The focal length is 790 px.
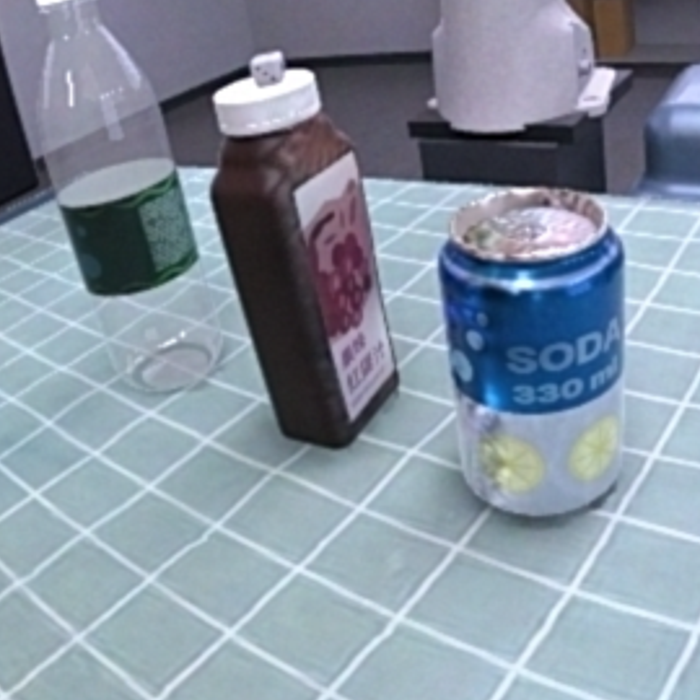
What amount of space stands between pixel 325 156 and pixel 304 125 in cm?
1.7

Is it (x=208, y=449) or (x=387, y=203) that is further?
(x=387, y=203)

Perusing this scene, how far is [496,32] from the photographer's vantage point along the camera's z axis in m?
0.637

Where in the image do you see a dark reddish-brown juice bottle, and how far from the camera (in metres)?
[330,315], 0.322 metres

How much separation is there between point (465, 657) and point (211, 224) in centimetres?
46.0

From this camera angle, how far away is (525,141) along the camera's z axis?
673 millimetres

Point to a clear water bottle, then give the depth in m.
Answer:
(120, 268), 0.372 m

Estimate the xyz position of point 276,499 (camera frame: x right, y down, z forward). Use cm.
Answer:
(-3.1, 6.4, 33.0)

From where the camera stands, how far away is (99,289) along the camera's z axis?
382 mm

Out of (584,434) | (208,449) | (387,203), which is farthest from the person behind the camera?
(387,203)

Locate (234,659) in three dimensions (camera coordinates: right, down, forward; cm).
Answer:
(-4.1, 10.9, 26.1)

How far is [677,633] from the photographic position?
23.1cm

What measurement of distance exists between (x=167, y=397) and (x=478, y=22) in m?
0.438

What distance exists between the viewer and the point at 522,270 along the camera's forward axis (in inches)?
9.32

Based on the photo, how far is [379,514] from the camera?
31.2 cm

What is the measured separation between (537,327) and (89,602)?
0.662 ft

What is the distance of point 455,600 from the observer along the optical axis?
267 millimetres

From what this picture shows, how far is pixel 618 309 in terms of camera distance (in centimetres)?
25.0
